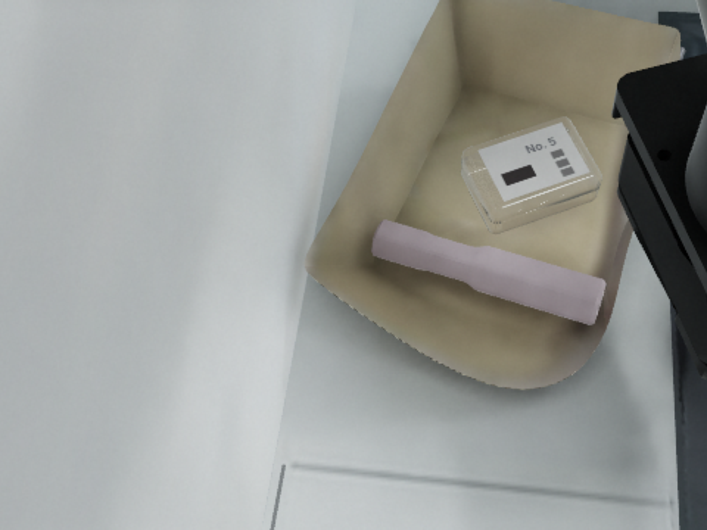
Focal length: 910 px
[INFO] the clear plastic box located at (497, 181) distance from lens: 16.3 in
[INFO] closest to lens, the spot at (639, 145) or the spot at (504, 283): The spot at (639, 145)
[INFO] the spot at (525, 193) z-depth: 16.2 in
